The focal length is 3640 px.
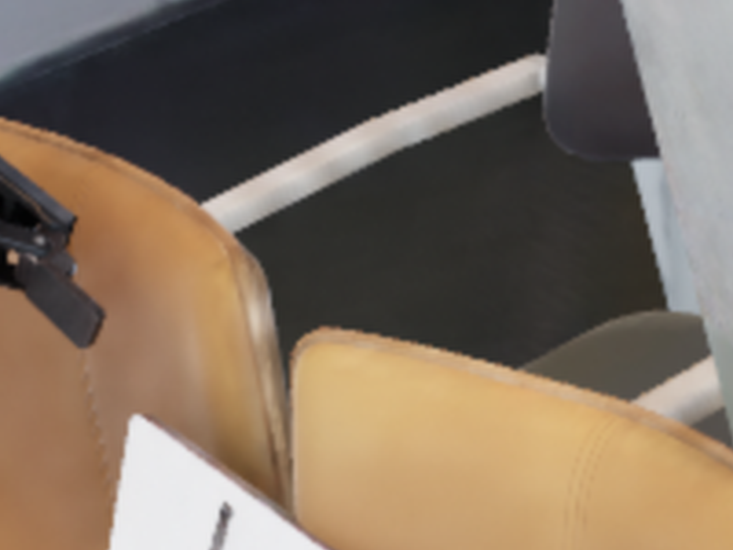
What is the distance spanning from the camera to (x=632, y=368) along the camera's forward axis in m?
2.515

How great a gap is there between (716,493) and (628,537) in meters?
0.045

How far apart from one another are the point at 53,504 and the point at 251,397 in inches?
10.59

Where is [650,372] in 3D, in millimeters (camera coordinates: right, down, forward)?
(194, 67, 2503)

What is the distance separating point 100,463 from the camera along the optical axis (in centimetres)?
165.5

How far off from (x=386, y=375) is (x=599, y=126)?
3.883ft

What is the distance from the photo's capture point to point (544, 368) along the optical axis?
2548mm

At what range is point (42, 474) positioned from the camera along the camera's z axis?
1.720m

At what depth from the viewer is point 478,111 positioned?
2.549 m

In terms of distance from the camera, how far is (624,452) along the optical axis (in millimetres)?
1244

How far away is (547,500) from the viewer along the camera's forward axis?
4.170ft

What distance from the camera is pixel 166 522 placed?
146.9 cm

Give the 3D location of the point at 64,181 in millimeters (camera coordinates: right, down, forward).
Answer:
(-135, -42, 1630)

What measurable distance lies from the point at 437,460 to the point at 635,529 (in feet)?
0.364

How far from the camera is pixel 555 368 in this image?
100.16 inches

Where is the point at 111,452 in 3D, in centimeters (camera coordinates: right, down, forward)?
(-11.5, 8.0, 163.7)

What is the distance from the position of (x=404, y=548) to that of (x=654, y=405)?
68.7cm
